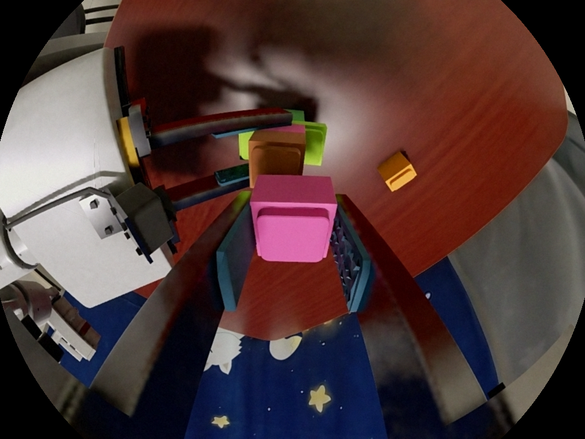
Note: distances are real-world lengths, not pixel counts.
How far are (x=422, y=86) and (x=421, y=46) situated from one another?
0.040m

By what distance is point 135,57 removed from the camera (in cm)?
12.1

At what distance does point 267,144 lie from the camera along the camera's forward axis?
108 millimetres

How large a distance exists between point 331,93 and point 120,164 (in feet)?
0.550

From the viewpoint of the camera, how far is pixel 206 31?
0.117 metres

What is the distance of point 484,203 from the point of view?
22.8 centimetres

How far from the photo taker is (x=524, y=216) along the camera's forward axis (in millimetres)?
194

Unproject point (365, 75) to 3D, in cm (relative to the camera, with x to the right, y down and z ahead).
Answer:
(6.4, -12.7, 14.5)

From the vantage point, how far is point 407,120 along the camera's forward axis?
0.554 feet

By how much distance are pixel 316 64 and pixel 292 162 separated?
0.107m

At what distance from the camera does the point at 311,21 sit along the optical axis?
0.115m

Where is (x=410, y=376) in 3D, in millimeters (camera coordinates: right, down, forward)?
(18, 24, 22)

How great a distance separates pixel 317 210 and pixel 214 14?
0.190m

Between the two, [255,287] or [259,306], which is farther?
[259,306]

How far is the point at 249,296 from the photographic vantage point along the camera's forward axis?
408 mm

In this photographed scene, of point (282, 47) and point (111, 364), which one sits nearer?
point (111, 364)

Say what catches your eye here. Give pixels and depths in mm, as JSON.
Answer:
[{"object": "yellow sloped brick", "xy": [394, 171], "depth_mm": 183}, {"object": "pink brick", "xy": [301, 211], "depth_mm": 74}]
